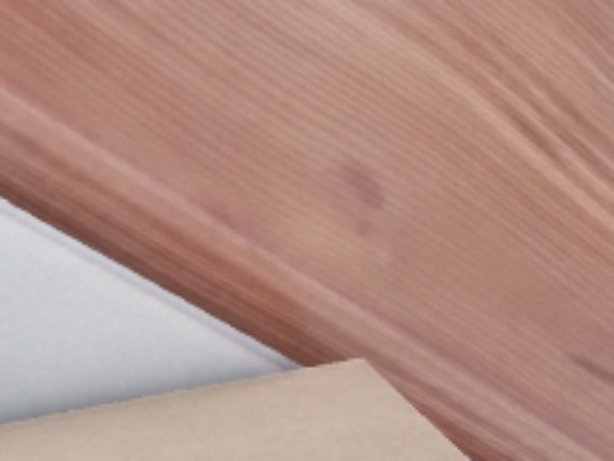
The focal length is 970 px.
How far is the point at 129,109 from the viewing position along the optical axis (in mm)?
249

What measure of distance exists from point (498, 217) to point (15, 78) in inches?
5.85

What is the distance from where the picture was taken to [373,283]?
0.292m

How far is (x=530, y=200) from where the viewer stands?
11.93 inches

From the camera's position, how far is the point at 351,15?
26.4 centimetres

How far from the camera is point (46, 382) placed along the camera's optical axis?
23.5 cm

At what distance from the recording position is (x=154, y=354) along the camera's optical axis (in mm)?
245

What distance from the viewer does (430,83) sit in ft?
0.916

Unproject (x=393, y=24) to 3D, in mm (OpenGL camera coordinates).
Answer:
(22, 56, -270)

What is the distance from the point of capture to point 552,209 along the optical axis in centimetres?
30.7

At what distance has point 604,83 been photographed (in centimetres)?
30.0

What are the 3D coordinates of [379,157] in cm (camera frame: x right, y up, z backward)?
(1.9, 2.0, -28.0)

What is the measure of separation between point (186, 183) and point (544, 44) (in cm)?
11.0

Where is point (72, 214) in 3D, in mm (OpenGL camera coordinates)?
(-62, 4, -251)
